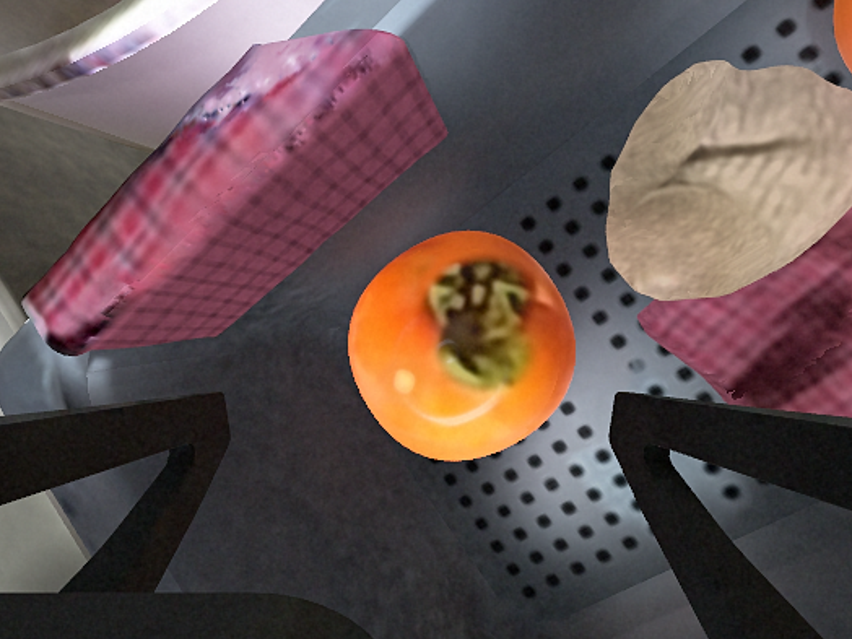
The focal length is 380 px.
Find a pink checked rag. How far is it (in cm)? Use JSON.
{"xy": [217, 176], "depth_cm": 8.4}
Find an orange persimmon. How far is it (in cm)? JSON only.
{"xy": [483, 369], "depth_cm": 11.6}
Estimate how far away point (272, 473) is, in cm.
13.4
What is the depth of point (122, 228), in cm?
9.0
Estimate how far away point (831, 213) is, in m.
0.12
